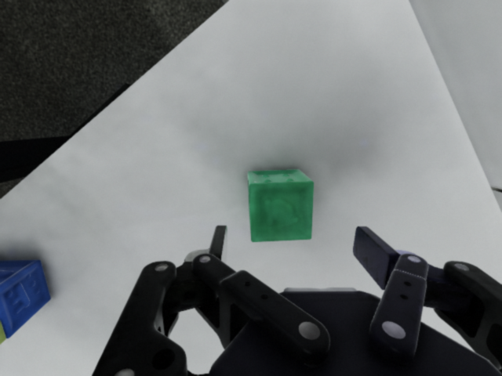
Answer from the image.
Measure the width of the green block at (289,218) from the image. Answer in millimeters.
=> ~55 millimeters
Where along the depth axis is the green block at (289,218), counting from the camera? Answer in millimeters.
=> ~204 millimeters
